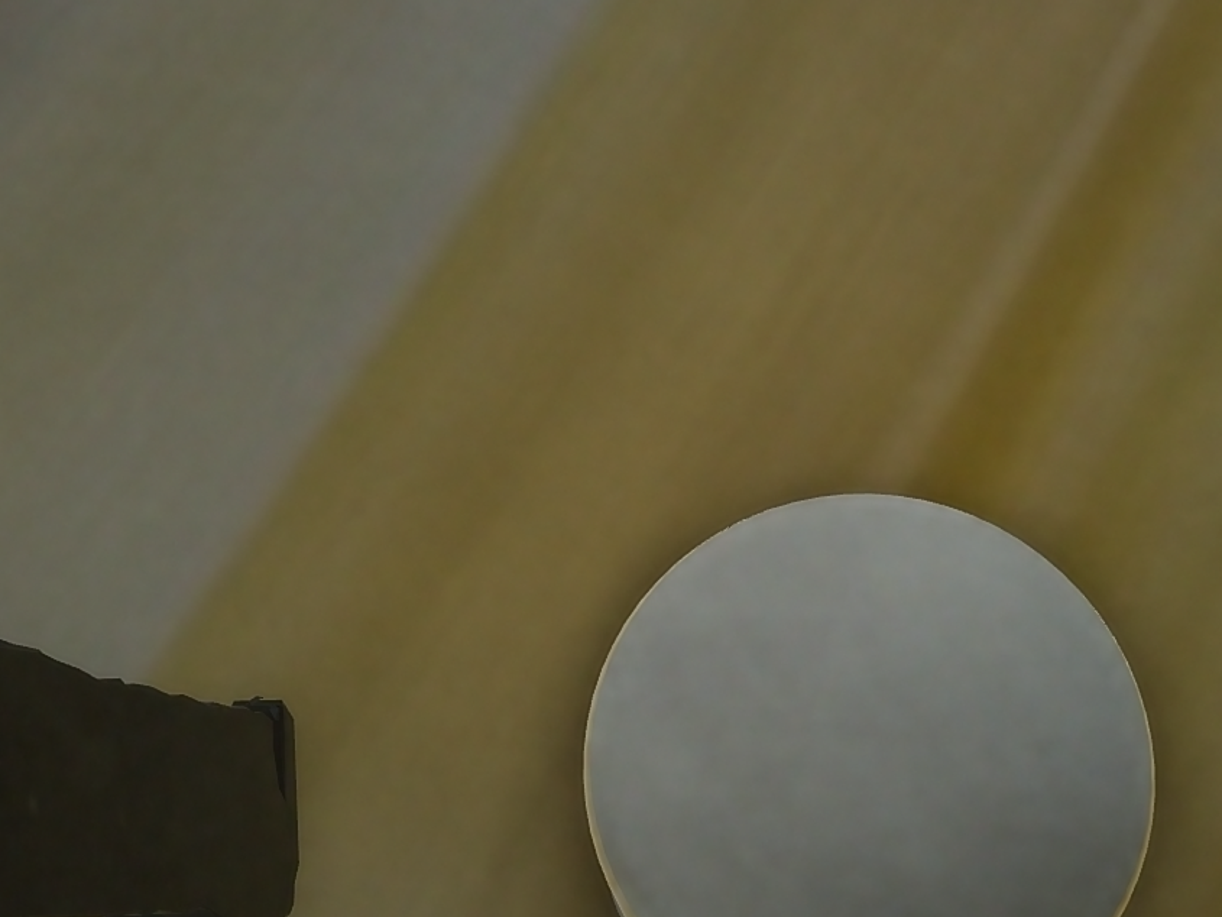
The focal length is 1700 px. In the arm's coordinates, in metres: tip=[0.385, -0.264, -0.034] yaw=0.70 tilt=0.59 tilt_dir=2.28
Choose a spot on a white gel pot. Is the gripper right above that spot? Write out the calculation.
White gel pot: pixel (933, 735)
Where the gripper would land: (857, 850)
Offset right in the picture ≈ 0.004 m
Offset up in the picture ≈ 0.007 m
Picture right, in the arm's axes = (cos(yaw), sin(yaw)) = (cos(0.70), sin(0.70)) = (0.765, 0.644)
Picture up, in the arm's axes = (-sin(yaw), cos(yaw)) = (-0.644, 0.765)
Move = offset right × picture right + offset up × picture up = 0.004 × (0.765, 0.644) + 0.007 × (-0.644, 0.765) = (-0.001, 0.008) m
Target = tip + move = (0.385, -0.264) + (-0.001, 0.008) = (0.384, -0.256) m
Distance to move = √((-0.001)² + 0.008²) = 0.008 m
Lined up (within 0.02 m)? 0.008 < 0.02, so yes
